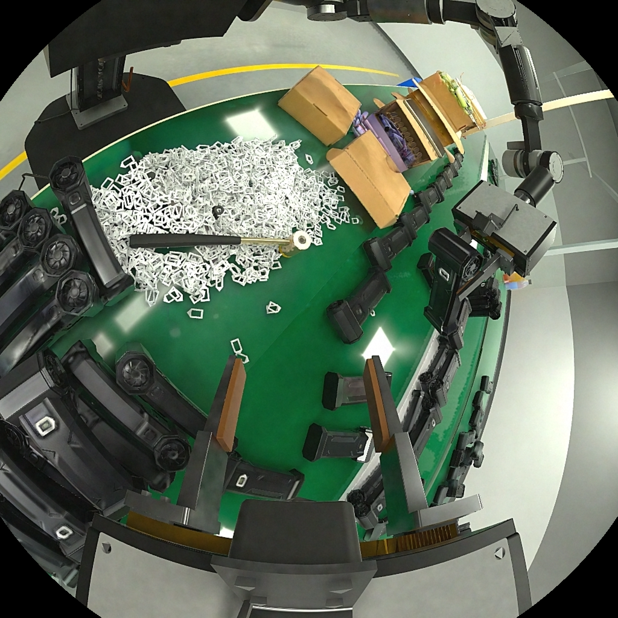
the flat tablet panel at (x=423, y=120) depth estimate = 45.6 centimeters.
the surface at (x=239, y=437) to the flat tablet panel at (x=423, y=120) straight line = 74.9 centimeters.
the surface at (x=71, y=303) observed depth = 15.2 centimeters.
